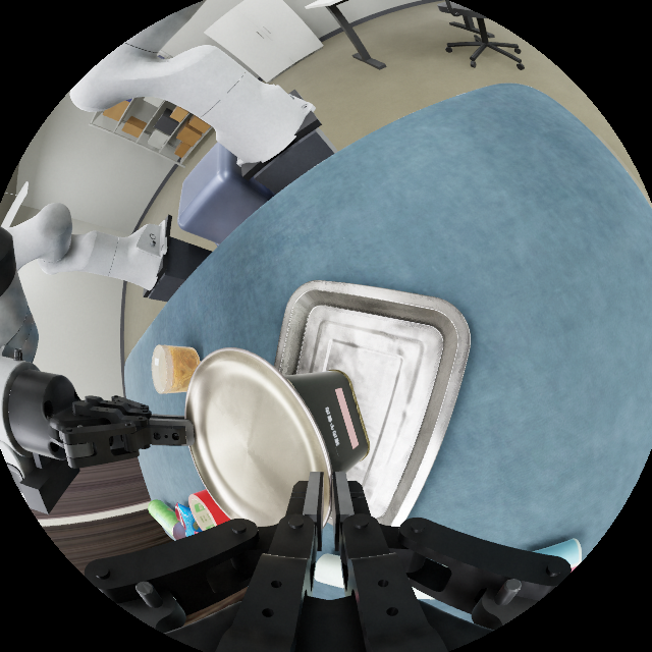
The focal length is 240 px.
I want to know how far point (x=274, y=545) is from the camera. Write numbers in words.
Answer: Five centimetres.
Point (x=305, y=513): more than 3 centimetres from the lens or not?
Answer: Yes.
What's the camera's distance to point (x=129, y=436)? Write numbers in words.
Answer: Twelve centimetres.
